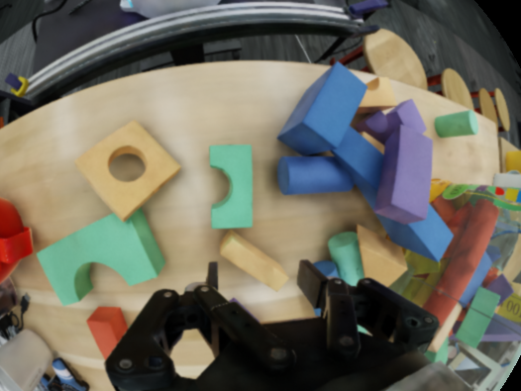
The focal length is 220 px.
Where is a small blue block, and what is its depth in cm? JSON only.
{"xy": [298, 172], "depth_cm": 19.4}
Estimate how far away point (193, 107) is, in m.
0.215
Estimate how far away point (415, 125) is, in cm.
15.7
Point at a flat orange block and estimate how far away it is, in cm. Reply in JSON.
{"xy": [278, 277], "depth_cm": 21.1}
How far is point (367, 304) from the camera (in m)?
0.105
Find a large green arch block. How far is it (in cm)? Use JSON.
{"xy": [123, 254], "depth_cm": 19.4}
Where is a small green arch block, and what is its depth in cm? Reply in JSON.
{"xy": [237, 207], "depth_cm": 19.6}
